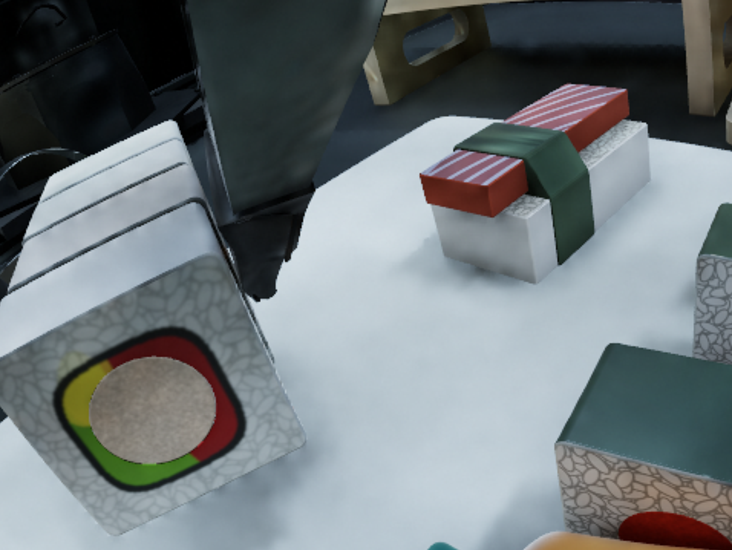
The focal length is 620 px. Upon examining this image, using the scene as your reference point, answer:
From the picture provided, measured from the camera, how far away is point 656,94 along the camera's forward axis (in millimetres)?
285

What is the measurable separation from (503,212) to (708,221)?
6.7 centimetres

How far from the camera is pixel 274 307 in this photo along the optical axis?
0.643ft

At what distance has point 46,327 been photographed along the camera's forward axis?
0.07 meters

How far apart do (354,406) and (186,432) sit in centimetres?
6.6

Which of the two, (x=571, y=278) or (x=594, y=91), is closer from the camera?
(x=571, y=278)

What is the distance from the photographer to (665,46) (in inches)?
13.96

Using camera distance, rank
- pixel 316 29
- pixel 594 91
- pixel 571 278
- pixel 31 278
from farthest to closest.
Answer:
pixel 594 91
pixel 571 278
pixel 31 278
pixel 316 29

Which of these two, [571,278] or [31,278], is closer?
[31,278]

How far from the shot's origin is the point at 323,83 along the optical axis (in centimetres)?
6.8

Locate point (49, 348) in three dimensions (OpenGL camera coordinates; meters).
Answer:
(-0.041, -0.008, -0.073)

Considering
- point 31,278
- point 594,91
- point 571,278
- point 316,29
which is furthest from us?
point 594,91

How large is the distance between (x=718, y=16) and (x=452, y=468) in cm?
23.9

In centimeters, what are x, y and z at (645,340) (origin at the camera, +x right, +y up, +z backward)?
(6.5, -1.5, -13.5)

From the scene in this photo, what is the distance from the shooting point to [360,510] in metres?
0.12

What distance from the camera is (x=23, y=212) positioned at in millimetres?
365

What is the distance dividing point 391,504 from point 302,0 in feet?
0.32

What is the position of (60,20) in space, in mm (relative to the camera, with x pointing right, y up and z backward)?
(-235, 195, -411)

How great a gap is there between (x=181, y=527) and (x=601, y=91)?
7.06 inches

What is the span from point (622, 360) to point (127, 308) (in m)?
0.07

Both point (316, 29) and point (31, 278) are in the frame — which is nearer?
point (316, 29)

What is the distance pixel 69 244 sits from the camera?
0.10 m

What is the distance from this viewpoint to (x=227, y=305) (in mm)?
81
